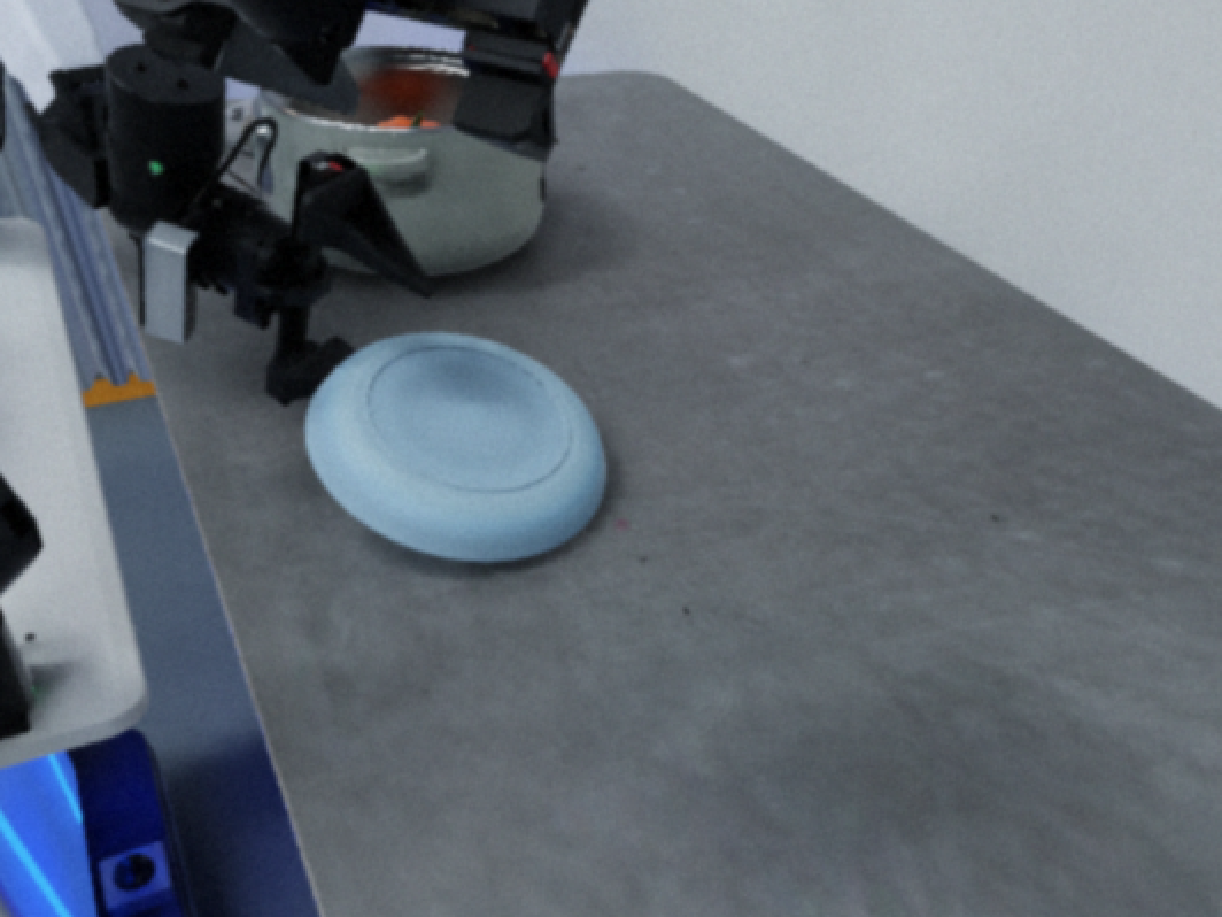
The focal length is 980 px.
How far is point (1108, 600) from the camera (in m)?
0.611
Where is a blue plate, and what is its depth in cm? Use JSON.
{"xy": [511, 469], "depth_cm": 60.3}
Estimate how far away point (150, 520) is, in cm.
175.7
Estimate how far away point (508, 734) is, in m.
0.503
